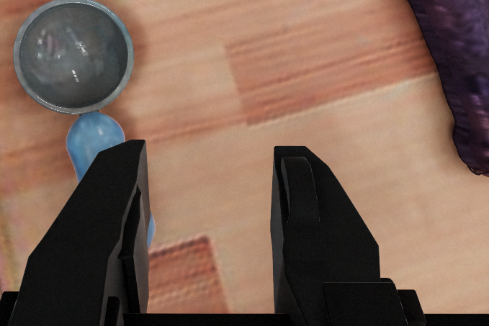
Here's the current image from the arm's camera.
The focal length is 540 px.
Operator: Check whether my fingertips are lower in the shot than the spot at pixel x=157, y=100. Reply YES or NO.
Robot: YES
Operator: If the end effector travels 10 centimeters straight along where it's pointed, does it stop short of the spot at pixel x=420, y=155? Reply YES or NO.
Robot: NO
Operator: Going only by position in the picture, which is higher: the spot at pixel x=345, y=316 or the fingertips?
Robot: the fingertips
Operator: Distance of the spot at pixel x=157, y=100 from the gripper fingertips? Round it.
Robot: about 6 centimeters
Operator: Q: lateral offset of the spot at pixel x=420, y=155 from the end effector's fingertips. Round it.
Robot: 7 centimeters to the right
